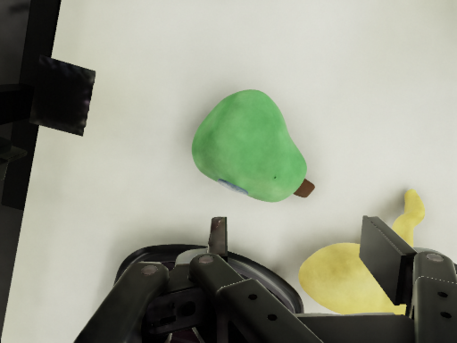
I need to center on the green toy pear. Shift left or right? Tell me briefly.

Left!

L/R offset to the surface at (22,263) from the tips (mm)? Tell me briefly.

My estimate is 204 mm left.

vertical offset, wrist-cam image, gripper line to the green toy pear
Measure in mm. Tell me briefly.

Roughly 32 mm up.

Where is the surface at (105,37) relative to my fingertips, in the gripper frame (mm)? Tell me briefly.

Shift 117 mm left, 98 mm up and 113 mm forward.

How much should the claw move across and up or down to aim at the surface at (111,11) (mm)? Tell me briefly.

Shift 112 mm left and 115 mm up.

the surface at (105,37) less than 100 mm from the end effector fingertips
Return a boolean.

false

